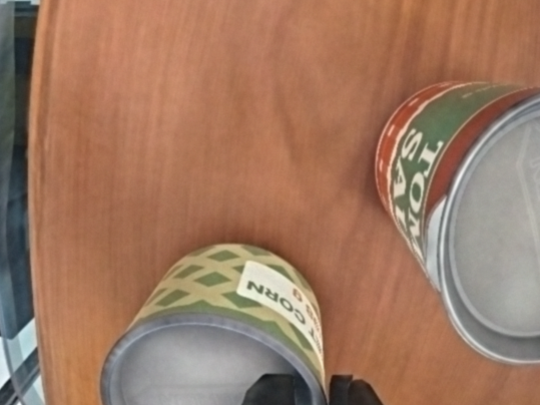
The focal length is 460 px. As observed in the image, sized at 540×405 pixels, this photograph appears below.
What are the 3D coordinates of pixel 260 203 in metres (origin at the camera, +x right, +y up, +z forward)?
(-0.003, 0.000, 0.172)

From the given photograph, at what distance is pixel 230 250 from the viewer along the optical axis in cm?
15.5

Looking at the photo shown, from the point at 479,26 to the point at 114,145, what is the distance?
0.143 metres

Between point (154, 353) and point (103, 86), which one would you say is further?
point (103, 86)

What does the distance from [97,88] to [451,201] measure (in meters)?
0.136

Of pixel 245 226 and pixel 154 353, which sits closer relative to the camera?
pixel 154 353

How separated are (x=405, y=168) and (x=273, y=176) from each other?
0.061 meters

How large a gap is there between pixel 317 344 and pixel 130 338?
0.178 feet

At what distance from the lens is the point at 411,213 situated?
0.109 m

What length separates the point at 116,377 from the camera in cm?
12.2

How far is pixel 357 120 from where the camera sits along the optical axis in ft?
0.529

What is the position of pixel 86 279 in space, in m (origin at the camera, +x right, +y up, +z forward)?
(-0.079, -0.032, 0.186)

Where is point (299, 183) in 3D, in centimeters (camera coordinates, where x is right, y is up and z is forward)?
(1.1, 0.7, 16.9)

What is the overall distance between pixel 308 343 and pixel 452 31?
0.118 m

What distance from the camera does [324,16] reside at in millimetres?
152

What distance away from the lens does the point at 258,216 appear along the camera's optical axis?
17.3 cm

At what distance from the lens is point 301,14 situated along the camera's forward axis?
6.02 inches

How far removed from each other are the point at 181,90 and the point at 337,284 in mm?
94

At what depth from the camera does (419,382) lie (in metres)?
0.189

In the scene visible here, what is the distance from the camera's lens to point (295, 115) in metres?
0.162
